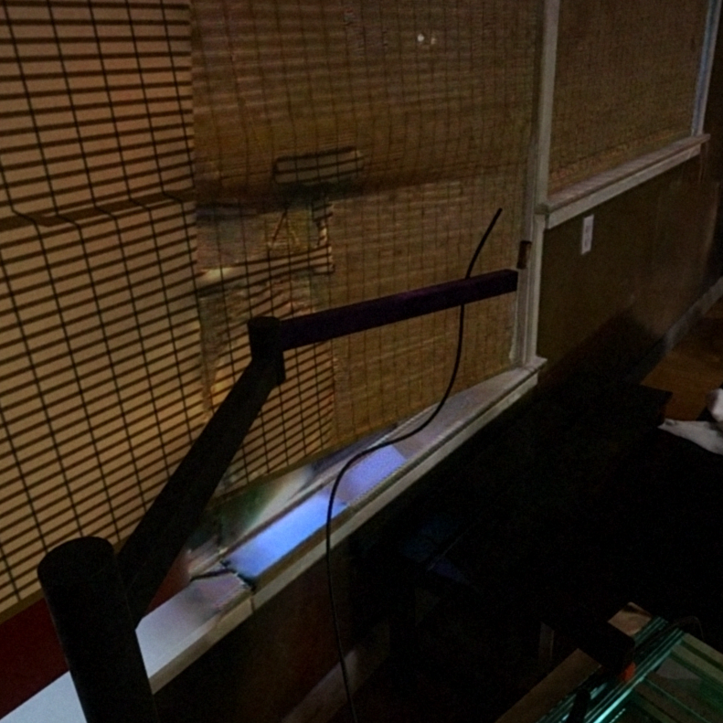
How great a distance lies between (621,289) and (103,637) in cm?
248.7

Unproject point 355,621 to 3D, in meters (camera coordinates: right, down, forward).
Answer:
(-0.015, 0.609, 1.541)

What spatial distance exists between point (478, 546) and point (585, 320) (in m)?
1.17

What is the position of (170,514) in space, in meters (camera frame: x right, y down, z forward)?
(-0.113, 0.091, 0.390)

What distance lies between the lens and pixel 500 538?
1.39 meters

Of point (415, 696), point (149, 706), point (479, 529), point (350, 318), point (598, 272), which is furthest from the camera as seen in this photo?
point (598, 272)

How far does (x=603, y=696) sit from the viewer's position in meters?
0.67

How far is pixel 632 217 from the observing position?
7.915ft

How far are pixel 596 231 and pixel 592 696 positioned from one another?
175.5cm

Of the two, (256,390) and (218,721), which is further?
(218,721)

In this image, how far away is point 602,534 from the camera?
6.750 ft

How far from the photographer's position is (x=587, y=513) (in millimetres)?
2154

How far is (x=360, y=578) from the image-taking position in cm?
151.6

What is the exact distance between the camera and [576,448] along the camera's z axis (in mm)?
1684

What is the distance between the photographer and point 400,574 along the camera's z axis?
1.40 m

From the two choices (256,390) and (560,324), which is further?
(560,324)

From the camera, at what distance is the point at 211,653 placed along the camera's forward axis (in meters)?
1.18

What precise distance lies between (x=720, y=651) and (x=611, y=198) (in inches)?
65.16

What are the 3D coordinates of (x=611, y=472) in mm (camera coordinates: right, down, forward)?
(602, 268, 1603)

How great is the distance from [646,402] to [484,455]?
54.7 cm

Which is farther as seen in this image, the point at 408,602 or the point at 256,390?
the point at 408,602

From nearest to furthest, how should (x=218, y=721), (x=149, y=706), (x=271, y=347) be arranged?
(x=149, y=706) < (x=271, y=347) < (x=218, y=721)

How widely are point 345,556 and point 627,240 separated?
1646 millimetres
